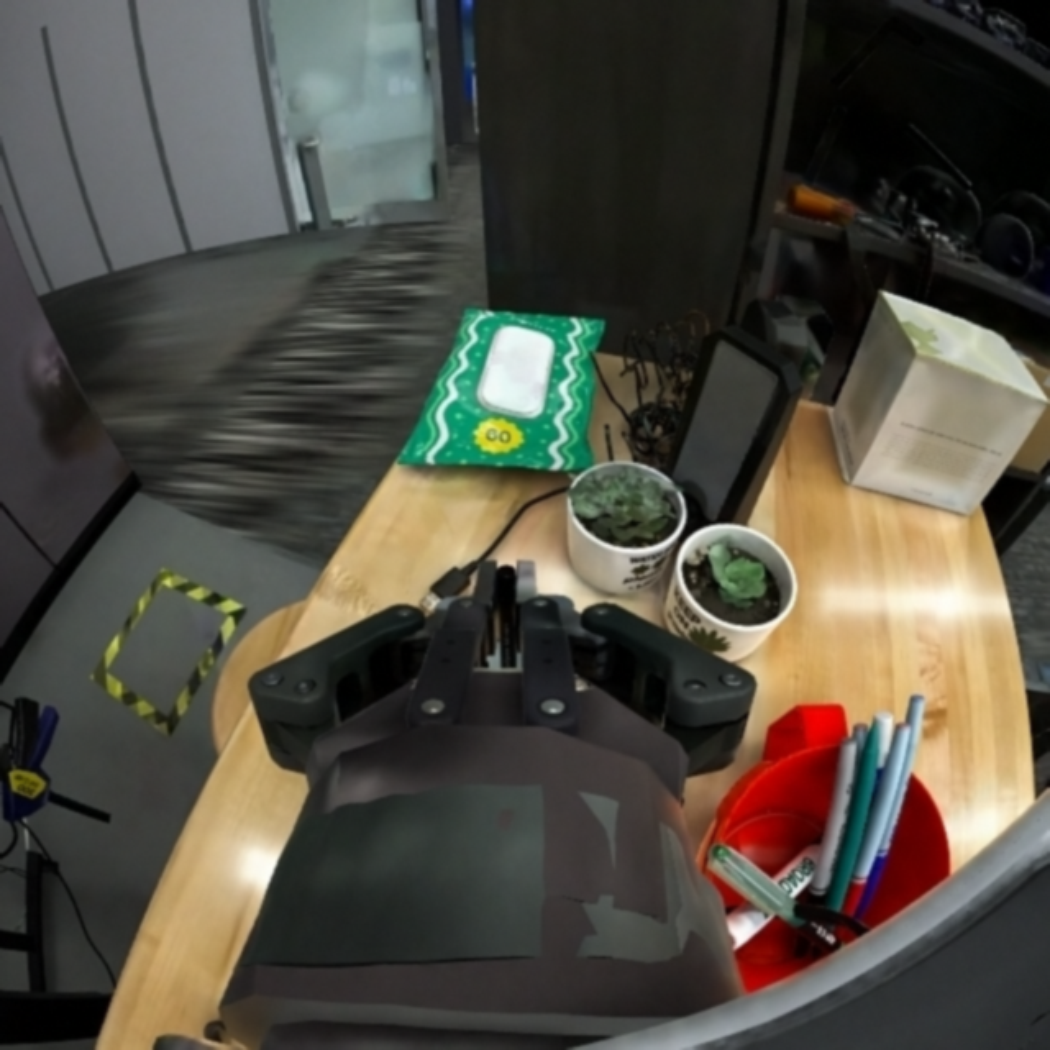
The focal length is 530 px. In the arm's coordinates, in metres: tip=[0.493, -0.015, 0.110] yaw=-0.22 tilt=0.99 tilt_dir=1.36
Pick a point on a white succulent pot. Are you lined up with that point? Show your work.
White succulent pot: pixel (760, 586)
Spot straight below the gripper: (516, 693)
Gap right in the picture ≈ 0.154 m
Gap up in the picture ≈ 0.053 m
Picture right, in the arm's axes = (cos(yaw), sin(yaw)) = (cos(-0.22), sin(-0.22)) = (0.976, -0.218)
Picture up, in the arm's axes = (-sin(yaw), cos(yaw)) = (0.218, 0.976)
Move = gap right × picture right + gap up × picture up = 0.154 × (0.976, -0.218) + 0.053 × (0.218, 0.976) = (0.162, 0.018) m
Target = tip + move = (0.493, -0.015) + (0.162, 0.018) = (0.655, 0.003) m
Length of the move = √(0.162² + 0.018²) = 0.163 m
Lined up (within 0.02 m)? 0.163 ≥ 0.02, so no
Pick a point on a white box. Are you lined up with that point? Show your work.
White box: pixel (898, 401)
Spot straight below the gripper: (516, 693)
Gap right in the picture ≈ 0.315 m
Gap up in the picture ≈ 0.189 m
Picture right, in the arm's axes = (cos(yaw), sin(yaw)) = (cos(-0.22), sin(-0.22)) = (0.976, -0.218)
Picture up, in the arm's axes = (-sin(yaw), cos(yaw)) = (0.218, 0.976)
Move = gap right × picture right + gap up × picture up = 0.315 × (0.976, -0.218) + 0.189 × (0.218, 0.976) = (0.349, 0.116) m
Target = tip + move = (0.493, -0.015) + (0.349, 0.116) = (0.842, 0.101) m
Length of the move = √(0.349² + 0.116²) = 0.368 m
Lined up (within 0.02 m)? 0.368 ≥ 0.02, so no
